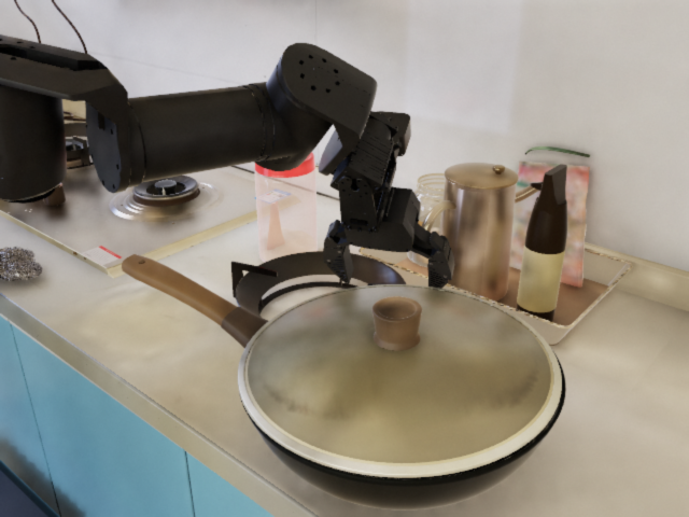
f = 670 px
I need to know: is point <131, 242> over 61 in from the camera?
Nope.

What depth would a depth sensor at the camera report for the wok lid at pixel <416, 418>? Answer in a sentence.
It's about 23.1 in away.

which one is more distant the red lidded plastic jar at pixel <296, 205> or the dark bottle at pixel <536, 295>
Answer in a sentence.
I think the red lidded plastic jar.

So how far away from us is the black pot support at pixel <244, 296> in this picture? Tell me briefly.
About 37.5 in from the camera.

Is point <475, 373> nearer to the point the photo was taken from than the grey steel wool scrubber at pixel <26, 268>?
Yep.

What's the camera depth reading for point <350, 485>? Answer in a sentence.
It's 22.3 in away.

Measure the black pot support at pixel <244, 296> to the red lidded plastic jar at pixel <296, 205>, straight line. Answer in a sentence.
It comes to 7.5 in.

